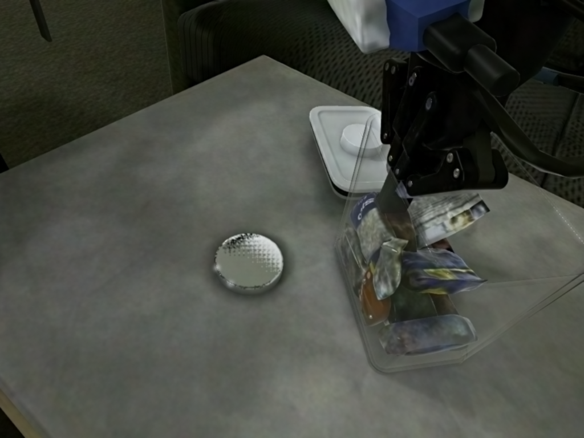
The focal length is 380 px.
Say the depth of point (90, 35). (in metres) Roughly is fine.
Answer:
1.55
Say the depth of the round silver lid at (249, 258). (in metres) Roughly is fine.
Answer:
0.35
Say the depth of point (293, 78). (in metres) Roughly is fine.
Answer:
0.62
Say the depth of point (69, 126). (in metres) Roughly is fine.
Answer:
1.15
